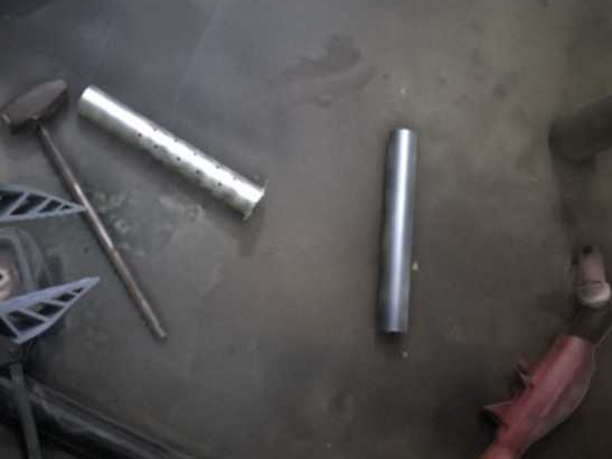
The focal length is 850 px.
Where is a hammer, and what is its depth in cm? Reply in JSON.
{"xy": [29, 110], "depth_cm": 60.6}
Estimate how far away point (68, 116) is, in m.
0.636
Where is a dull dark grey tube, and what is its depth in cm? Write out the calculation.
Location: (575, 133)
Opposite edges: (579, 106), (600, 152)
Apparent size = sqrt((600 - 579)**2 + (152 - 106)**2) = 51 px
True size ~ 4.0 cm
Depth = focal length * true size / apparent size = 850 * 4.0 / 51 = 66.7 cm
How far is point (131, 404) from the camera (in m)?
0.616
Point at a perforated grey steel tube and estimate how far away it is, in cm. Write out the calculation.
Location: (162, 142)
Opposite edges: (77, 104), (258, 204)
Apparent size = sqrt((258 - 77)**2 + (204 - 104)**2) = 207 px
True size ~ 15.1 cm
Depth = focal length * true size / apparent size = 850 * 15.1 / 207 = 62.0 cm
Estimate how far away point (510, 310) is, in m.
0.684
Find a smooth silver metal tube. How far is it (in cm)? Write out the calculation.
Location: (397, 246)
Opposite edges: (392, 331), (402, 128)
Apparent size = sqrt((402 - 392)**2 + (331 - 128)**2) = 203 px
True size ~ 15.7 cm
Depth = focal length * true size / apparent size = 850 * 15.7 / 203 = 65.7 cm
